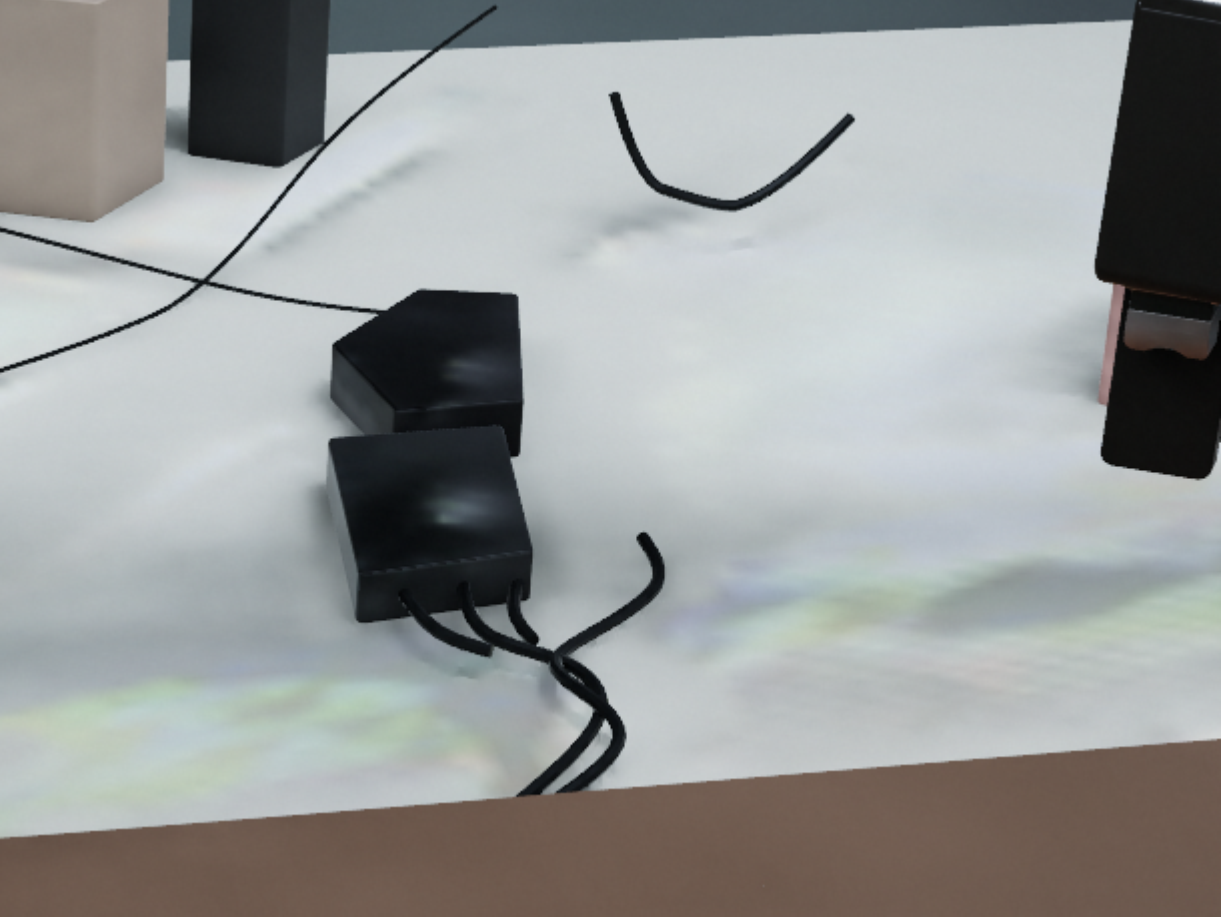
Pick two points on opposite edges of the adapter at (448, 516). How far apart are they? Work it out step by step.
Physical size: about 7.1 cm
Edge pixels: (336, 532), (522, 506)
Size in the image = sqrt((522 - 336)^2 + (532 - 506)^2) = 188 px
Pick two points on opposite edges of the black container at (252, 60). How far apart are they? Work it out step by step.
Physical size: about 6.5 cm
Edge pixels: (190, 58), (328, 64)
Size in the image = sqrt((328 - 190)^2 + (64 - 58)^2) = 138 px
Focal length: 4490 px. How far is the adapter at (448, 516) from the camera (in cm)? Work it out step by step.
Distance from the camera = focal length * physical size / size in the image = 4490 * 7.1 / 188 = 169.6 cm
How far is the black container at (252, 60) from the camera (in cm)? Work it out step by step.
Distance from the camera = focal length * physical size / size in the image = 4490 * 6.5 / 138 = 211.5 cm
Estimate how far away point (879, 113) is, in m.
2.12
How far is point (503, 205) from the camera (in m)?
2.00
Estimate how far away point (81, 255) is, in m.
1.93
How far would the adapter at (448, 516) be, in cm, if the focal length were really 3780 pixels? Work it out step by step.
Distance from the camera = focal length * physical size / size in the image = 3780 * 7.1 / 188 = 142.8 cm
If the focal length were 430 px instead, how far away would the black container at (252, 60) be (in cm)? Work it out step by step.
Distance from the camera = focal length * physical size / size in the image = 430 * 6.5 / 138 = 20.3 cm
